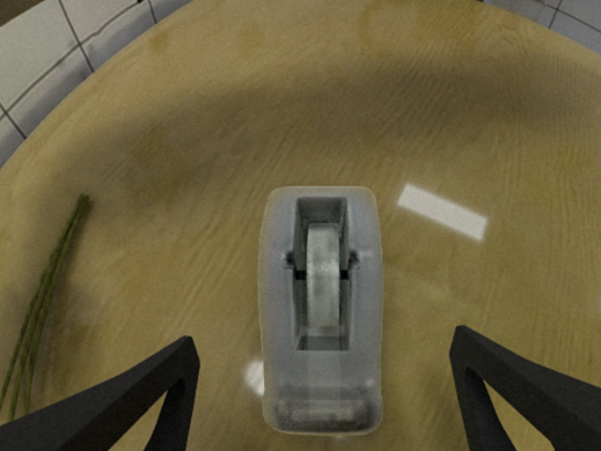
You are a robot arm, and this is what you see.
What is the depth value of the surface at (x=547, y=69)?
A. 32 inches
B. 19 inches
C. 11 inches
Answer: C
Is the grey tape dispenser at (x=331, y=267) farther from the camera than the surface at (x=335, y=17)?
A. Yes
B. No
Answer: B
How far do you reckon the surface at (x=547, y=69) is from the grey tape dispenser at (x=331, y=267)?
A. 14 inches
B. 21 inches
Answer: A
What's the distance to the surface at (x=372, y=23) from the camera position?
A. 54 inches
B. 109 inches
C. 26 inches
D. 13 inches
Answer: D
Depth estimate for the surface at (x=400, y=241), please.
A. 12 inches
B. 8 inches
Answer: B
